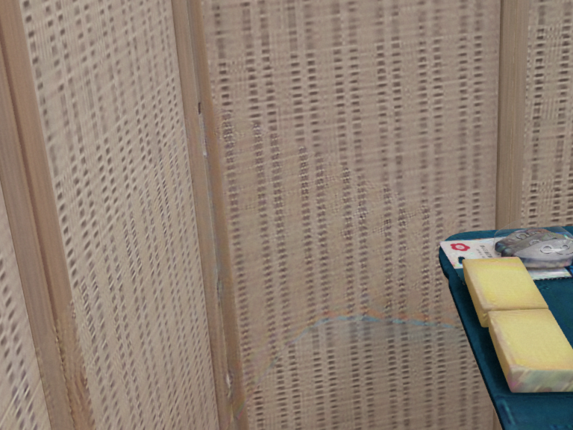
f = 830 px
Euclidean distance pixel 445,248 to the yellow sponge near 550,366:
31.4 centimeters
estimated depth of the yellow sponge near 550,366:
77.9 centimeters
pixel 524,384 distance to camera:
78.3 centimeters
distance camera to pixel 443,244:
108.7 centimeters
